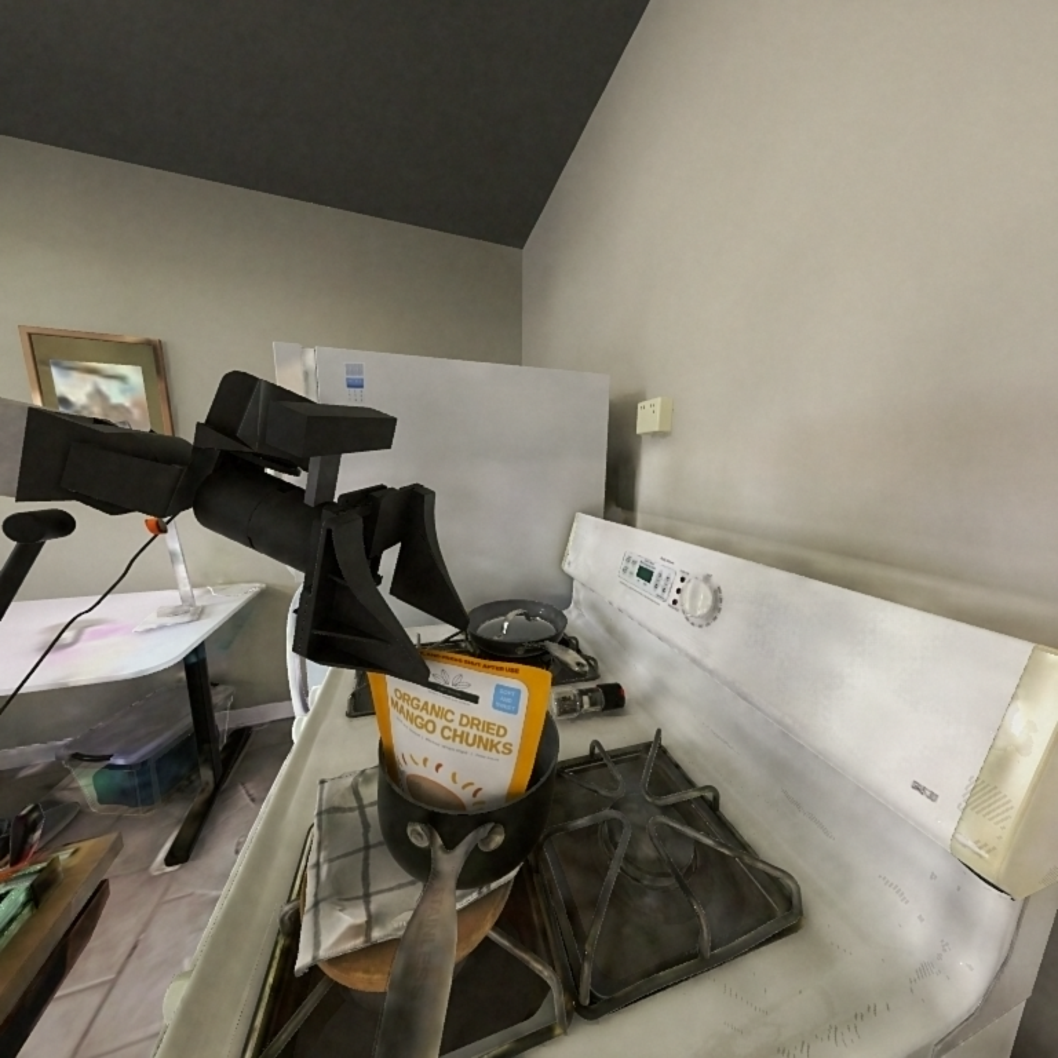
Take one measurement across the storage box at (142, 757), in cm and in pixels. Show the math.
True size ~ 41.7 cm
Edge pixels: (116, 713), (168, 801)
Size in pixels = sqrt((168 - 116)**2 + (801 - 713)**2) = 102 px
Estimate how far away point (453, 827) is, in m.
0.271
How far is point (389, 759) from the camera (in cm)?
33.0
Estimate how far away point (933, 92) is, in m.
0.435
